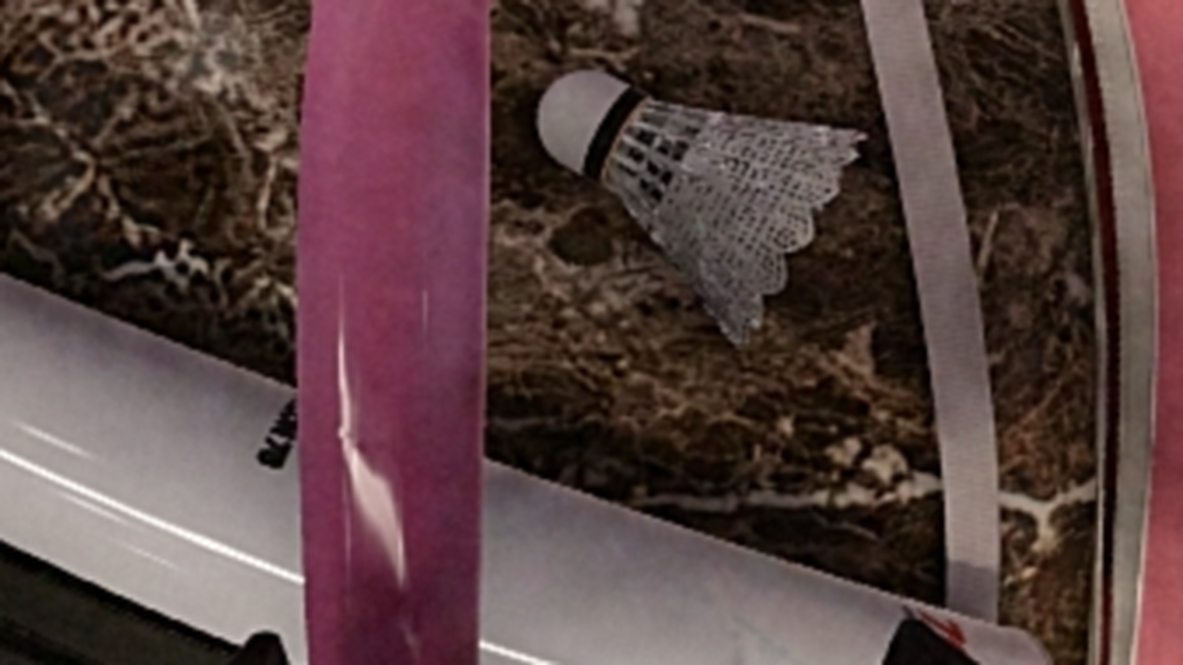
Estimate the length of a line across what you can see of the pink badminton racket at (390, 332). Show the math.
True size ≈ 2.5 cm
Opposite edges: (297, 332), (485, 332)
Apparent size = 485 - 297 = 188 px
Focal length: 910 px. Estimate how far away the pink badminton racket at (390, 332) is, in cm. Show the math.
Depth = focal length · true size / apparent size = 910 · 2.5 / 188 = 12.1 cm
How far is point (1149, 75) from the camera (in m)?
0.217
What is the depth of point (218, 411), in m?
0.195
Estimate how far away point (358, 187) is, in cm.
11.0
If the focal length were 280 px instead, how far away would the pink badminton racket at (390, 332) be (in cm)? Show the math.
Depth = focal length · true size / apparent size = 280 · 2.5 / 188 = 3.7 cm
